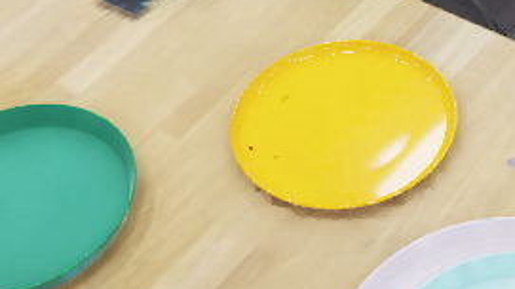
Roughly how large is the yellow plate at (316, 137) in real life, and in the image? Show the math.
Physical span ≈ 17.7 cm
Opposite edges: (230, 124), (455, 124)
Span in pixels = 455 − 230 = 225 px
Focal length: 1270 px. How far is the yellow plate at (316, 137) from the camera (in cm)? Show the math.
Depth = focal length × physical span ÷ span in pixels = 1270 × 17.7 ÷ 225 = 99.9 cm
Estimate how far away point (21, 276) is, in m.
0.909
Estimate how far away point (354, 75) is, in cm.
103.3
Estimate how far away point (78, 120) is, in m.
1.008
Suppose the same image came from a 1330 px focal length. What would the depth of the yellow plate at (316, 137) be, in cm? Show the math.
Depth = focal length × physical span ÷ span in pixels = 1330 × 17.7 ÷ 225 = 104.6 cm
